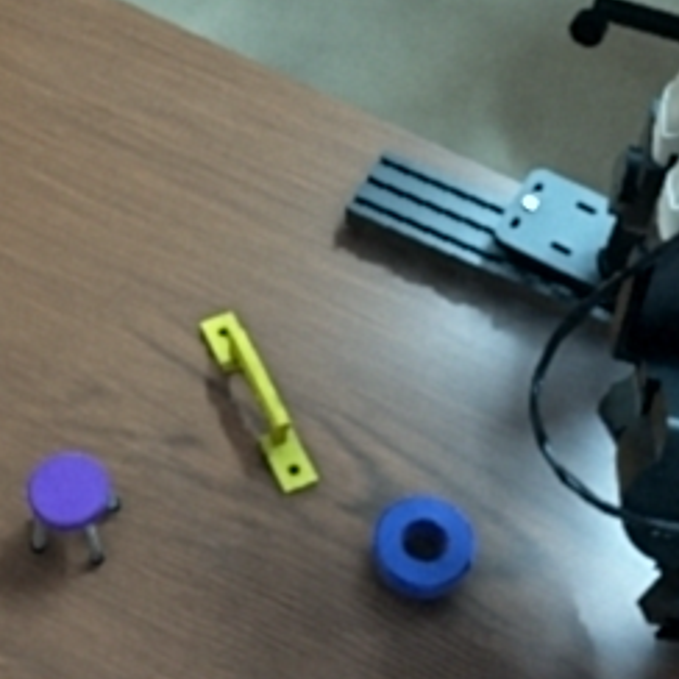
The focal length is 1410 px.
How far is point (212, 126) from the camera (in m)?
1.034
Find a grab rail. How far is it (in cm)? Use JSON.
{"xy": [232, 357], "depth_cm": 91.1}
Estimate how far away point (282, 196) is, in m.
1.003
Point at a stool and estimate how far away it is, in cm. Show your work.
Position in the image: (73, 491)
Edge pixels: (28, 497), (102, 513)
Apparent size = √((102 - 28)² + (513 - 497)²) = 76 px
Physical size ≈ 4.3 cm
Depth = focal length × physical size / apparent size = 1410 × 4.3 / 76 = 79.8 cm
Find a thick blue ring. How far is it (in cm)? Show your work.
Position in the image: (429, 510)
Edge pixels: (424, 495), (424, 598)
Apparent size = 598 - 495 = 103 px
Physical size ≈ 6.3 cm
Depth = focal length × physical size / apparent size = 1410 × 6.3 / 103 = 86.2 cm
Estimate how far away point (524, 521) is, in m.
0.875
